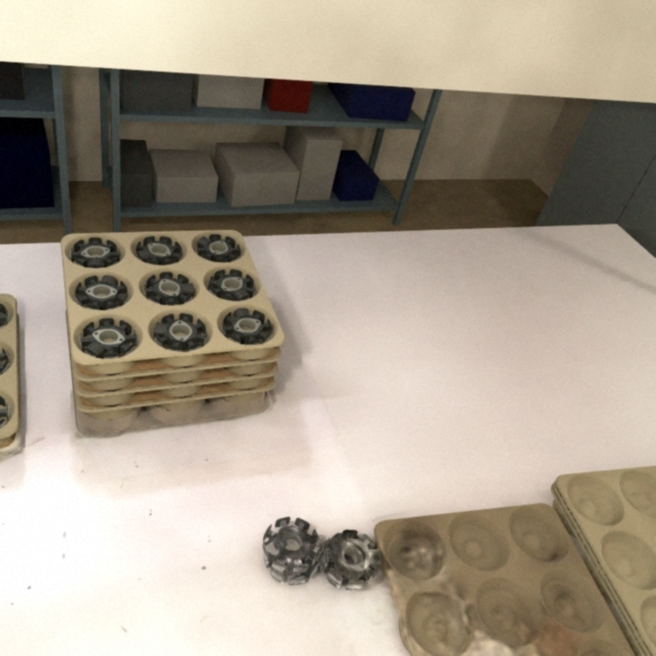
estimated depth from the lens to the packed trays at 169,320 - 1.09 m
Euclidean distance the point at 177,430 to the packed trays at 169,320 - 0.20 m
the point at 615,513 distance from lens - 1.15 m
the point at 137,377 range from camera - 1.06 m
